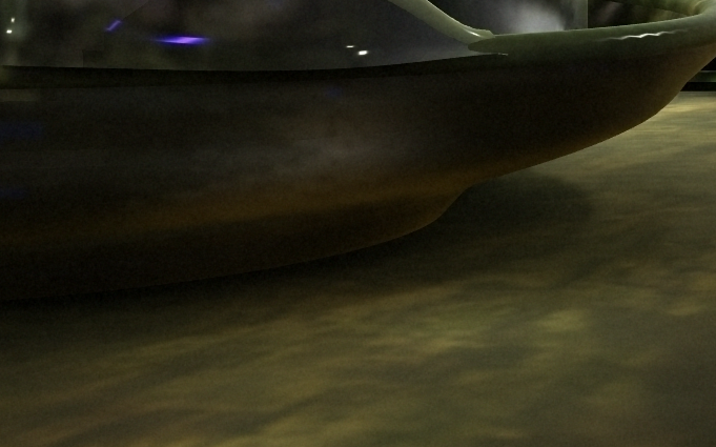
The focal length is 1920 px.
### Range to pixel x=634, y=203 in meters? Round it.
Roughly 0.36 metres from the viewpoint.

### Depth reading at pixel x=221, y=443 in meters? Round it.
Depth: 0.20 metres.

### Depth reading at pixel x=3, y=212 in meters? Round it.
Looks like 0.25 metres.

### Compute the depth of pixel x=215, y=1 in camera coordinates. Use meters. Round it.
About 0.24 metres.

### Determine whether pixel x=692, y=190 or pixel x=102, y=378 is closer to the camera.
The nearer one is pixel x=102, y=378.

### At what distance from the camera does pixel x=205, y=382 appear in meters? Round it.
Approximately 0.23 metres.

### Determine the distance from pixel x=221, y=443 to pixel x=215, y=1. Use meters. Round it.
It comes to 0.06 metres.

